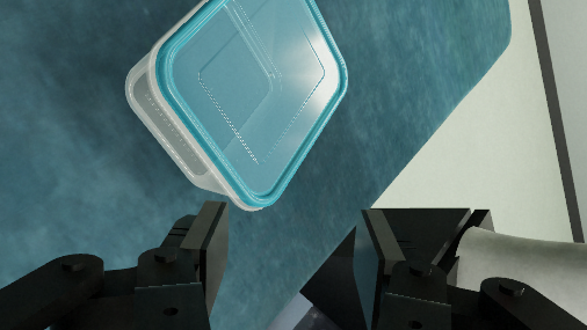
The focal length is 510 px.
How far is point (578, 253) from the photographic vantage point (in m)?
0.553

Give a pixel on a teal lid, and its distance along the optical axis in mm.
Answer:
[273, 107], 310 mm

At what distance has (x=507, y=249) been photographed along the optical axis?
594 millimetres

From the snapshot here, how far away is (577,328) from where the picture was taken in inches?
3.81

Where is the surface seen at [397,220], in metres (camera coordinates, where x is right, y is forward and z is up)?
(0.148, 0.725, -0.079)

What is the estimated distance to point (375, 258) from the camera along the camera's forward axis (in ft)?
0.416

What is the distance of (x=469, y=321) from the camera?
108mm

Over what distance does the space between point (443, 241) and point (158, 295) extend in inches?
23.05

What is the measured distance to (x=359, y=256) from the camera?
0.152 m

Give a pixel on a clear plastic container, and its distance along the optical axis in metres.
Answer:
(197,163), 0.294 metres

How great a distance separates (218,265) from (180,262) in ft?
0.105

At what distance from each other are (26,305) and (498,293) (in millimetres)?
93

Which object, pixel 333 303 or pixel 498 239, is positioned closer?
pixel 498 239

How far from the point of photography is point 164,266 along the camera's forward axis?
4.35 inches

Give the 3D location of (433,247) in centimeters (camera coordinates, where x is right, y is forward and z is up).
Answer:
(17.2, 62.6, -10.1)

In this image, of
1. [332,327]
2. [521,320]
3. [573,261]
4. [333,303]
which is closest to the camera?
[521,320]

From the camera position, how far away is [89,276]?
105 mm

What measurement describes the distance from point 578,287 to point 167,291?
0.553 meters

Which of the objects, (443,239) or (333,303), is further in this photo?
(333,303)
